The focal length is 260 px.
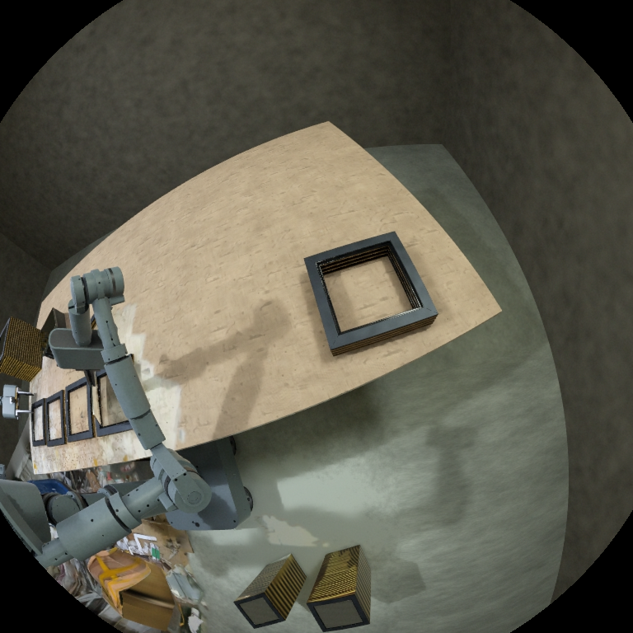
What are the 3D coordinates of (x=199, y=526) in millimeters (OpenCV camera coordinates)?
(-601, 1074, 898)

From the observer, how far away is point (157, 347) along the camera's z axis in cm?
58.2

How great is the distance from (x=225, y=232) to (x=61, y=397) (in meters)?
0.89

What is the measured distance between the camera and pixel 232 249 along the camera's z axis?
65.6 centimetres

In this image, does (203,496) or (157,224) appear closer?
(203,496)

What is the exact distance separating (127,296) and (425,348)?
88.1cm

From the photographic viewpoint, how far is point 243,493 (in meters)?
1.06

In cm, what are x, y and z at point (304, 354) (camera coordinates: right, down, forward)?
(-2.4, 7.6, 50.2)

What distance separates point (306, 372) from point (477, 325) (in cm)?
36.4

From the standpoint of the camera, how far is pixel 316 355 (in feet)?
1.63

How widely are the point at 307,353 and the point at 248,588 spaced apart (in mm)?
1377

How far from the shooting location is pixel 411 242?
1.833ft

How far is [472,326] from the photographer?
1.494ft

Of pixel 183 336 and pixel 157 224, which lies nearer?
pixel 183 336

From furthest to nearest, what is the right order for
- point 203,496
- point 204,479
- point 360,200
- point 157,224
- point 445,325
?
point 204,479 > point 157,224 > point 360,200 > point 445,325 > point 203,496

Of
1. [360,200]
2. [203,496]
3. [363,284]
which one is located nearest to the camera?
[203,496]

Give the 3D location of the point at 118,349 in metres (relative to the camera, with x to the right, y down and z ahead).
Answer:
(-0.315, 0.053, 0.319)

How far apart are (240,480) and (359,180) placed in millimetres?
1420

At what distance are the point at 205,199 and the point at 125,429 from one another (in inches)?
30.71

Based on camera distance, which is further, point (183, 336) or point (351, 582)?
point (351, 582)

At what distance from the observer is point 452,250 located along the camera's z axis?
0.53 metres

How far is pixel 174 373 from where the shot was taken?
0.54m

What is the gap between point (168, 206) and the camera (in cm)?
84.1
